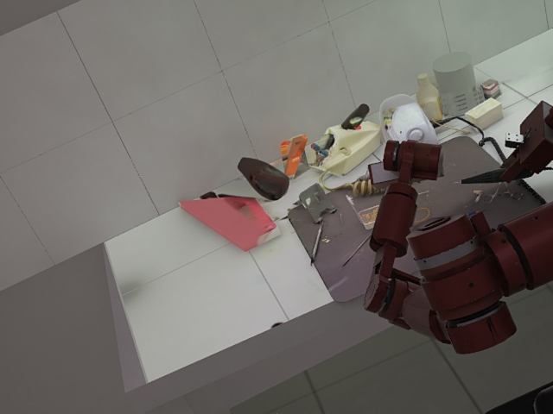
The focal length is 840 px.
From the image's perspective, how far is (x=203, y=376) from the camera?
1.752 metres

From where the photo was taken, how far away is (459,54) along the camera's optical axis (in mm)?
2109

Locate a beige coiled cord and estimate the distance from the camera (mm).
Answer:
[363,185], 1976 mm

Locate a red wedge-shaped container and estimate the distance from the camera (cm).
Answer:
(242, 216), 205.4 cm

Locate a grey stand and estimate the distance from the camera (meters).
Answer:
(315, 204), 1.978 meters

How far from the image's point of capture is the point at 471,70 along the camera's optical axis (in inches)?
81.72

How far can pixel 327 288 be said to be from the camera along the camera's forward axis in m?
1.775

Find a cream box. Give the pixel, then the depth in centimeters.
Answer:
(493,115), 206.0 centimeters

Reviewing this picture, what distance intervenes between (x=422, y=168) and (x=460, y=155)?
520mm

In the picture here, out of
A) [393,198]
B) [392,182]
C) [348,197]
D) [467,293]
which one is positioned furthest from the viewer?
[348,197]

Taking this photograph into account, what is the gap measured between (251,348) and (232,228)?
0.373 m

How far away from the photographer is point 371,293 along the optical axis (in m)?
1.401

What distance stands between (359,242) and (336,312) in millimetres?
184

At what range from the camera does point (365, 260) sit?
1.807 metres

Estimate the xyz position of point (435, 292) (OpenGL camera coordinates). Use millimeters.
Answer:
(199, -108, -1054)

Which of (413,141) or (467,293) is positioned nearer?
(467,293)

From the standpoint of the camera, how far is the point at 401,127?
80.82 inches

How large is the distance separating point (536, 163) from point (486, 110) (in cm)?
44.0

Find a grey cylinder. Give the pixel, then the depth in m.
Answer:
[463, 92], 2.091 m

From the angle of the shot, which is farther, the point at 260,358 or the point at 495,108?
the point at 495,108

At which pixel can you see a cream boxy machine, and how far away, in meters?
(343, 152), 2.077 meters

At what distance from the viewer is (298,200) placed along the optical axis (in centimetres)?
205.7

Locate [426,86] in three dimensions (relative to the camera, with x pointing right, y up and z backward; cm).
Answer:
(37.0, 29.8, -207.6)
